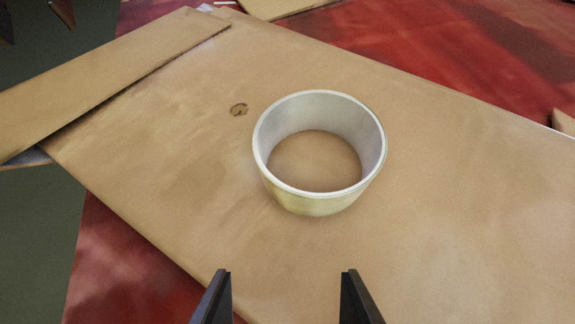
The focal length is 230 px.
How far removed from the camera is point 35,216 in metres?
1.216

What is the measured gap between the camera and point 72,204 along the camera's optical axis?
125.0 centimetres

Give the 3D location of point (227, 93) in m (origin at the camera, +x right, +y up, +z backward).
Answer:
(-0.063, 0.072, -0.237)

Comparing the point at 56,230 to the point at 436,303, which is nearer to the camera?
the point at 436,303

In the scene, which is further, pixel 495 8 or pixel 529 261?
pixel 495 8

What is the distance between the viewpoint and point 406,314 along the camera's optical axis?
0.142 m

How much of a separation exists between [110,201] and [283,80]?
197 mm

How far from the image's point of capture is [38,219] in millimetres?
1206

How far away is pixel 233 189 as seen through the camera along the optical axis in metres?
0.184

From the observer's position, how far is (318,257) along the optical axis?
15.8 centimetres

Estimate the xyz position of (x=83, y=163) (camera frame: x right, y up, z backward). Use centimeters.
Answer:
(-18.4, -0.2, -20.3)

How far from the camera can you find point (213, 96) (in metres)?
0.235

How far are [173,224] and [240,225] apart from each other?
0.052 metres

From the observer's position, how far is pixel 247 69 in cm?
25.8

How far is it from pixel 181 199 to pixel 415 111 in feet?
0.770

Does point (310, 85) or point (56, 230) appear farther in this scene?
point (56, 230)

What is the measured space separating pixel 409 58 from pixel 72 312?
0.435 metres
